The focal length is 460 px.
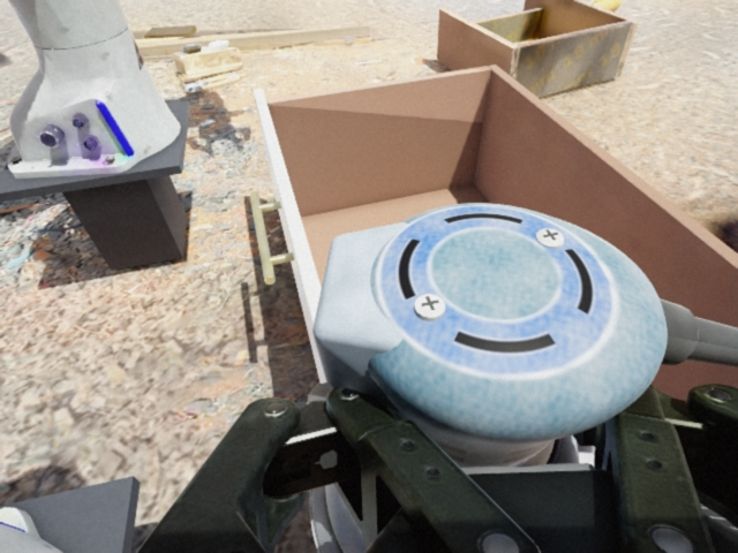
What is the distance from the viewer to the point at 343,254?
0.121 metres

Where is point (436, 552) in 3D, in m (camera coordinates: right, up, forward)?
(0.011, -0.043, 0.072)

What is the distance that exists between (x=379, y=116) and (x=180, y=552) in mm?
712

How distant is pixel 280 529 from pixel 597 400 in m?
0.076

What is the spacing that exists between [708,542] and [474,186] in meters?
0.833

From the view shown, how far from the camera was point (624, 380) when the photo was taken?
0.095 metres

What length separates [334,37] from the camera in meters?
1.423

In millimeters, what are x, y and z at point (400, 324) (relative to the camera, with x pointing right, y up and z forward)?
(7, -11, 102)

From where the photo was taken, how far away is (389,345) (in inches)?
3.97

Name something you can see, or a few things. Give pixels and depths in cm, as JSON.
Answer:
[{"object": "wooden offcut", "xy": [189, 65], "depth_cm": 123.5}]

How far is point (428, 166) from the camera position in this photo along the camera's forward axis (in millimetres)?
810

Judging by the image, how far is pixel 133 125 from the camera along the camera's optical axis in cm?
59.7

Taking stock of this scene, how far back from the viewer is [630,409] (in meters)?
0.107

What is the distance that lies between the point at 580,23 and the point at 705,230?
3.244 feet

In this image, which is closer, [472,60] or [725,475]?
[725,475]

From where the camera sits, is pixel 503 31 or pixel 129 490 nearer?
pixel 129 490

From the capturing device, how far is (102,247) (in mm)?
716

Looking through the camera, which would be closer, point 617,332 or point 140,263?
point 617,332
